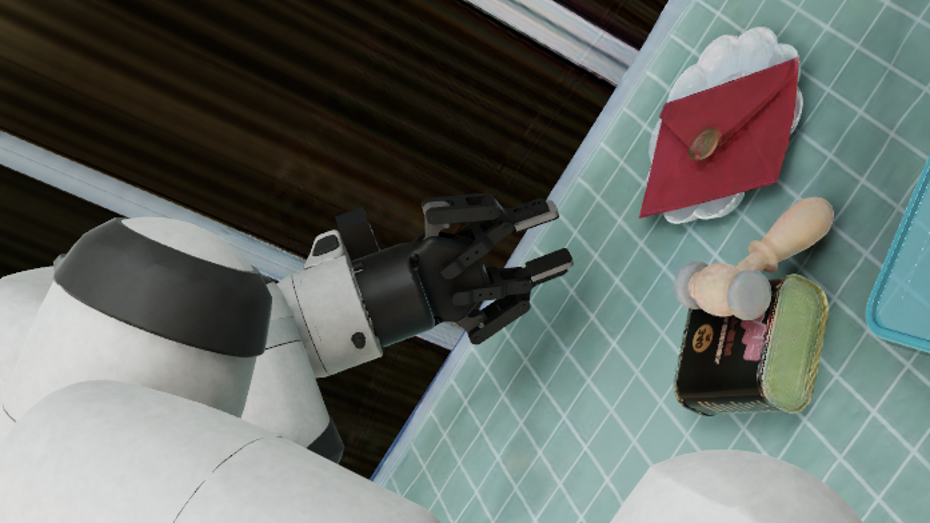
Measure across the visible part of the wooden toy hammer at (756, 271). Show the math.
Real size ≈ 11.6 cm
Opposite edges: (690, 308), (828, 231)
Size in pixels = sqrt((828 - 690)^2 + (308 - 231)^2) = 158 px
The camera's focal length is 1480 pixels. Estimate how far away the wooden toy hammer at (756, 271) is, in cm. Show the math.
Depth = focal length * real size / size in pixels = 1480 * 11.6 / 158 = 108.7 cm
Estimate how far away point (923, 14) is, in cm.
108.8
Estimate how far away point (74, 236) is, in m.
1.776
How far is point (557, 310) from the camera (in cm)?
134.7
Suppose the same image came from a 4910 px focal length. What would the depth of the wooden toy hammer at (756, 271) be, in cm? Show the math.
Depth = focal length * real size / size in pixels = 4910 * 11.6 / 158 = 360.5 cm
